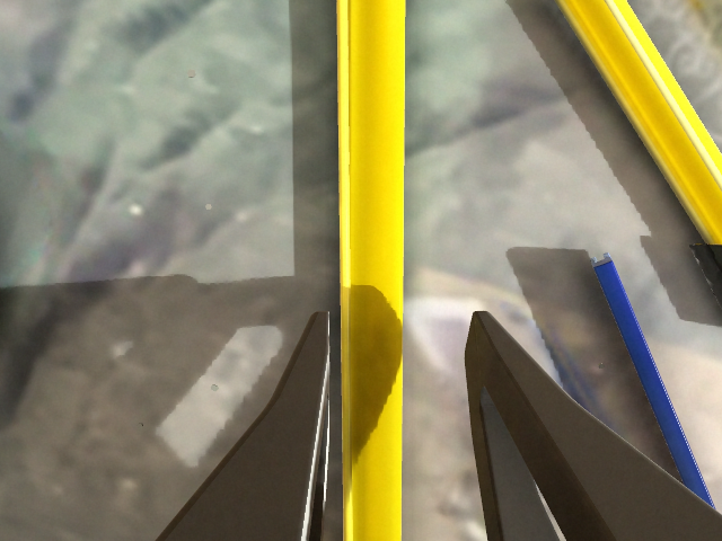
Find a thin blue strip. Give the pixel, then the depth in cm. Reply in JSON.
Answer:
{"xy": [686, 469], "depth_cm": 14.0}

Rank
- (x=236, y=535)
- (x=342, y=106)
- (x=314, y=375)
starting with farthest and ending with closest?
(x=342, y=106), (x=314, y=375), (x=236, y=535)

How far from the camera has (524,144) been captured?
0.149 meters

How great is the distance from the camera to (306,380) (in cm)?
9.7

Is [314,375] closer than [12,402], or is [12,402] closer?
[314,375]

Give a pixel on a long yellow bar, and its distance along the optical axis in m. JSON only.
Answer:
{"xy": [631, 54], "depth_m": 0.139}

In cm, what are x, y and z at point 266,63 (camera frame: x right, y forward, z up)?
(-2.2, 14.6, 4.9)

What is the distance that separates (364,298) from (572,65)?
2.90 inches

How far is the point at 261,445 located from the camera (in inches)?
3.21

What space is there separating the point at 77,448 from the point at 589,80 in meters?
0.150

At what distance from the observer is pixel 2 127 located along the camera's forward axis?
14.4 cm

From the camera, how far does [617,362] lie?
5.99 inches

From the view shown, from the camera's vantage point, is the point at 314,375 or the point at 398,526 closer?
the point at 314,375

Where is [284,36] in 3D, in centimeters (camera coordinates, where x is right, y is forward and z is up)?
(-1.8, 14.6, 5.5)

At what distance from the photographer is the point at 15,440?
14.7 centimetres

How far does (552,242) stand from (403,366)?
46 mm

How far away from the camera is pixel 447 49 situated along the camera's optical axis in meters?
0.148

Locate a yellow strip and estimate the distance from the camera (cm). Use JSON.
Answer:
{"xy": [384, 78], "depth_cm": 13.9}

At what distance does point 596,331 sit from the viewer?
0.152 metres

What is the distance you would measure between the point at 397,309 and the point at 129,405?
0.069m
